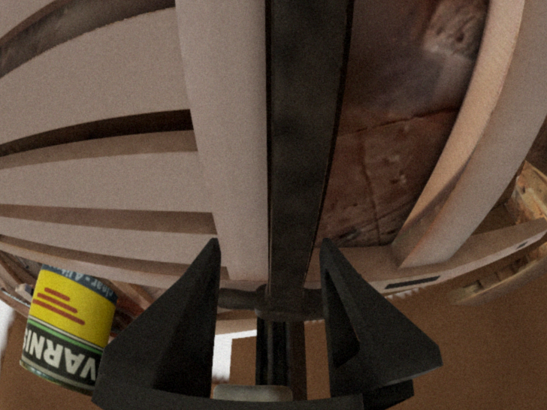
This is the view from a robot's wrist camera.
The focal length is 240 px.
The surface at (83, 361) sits 9 inches from the camera.
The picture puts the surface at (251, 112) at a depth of 4 inches.
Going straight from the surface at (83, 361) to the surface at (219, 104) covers 16 inches.
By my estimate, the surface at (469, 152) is 5 inches from the camera.
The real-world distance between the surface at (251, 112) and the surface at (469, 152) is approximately 5 inches.
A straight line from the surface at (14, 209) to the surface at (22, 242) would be 3 inches long.
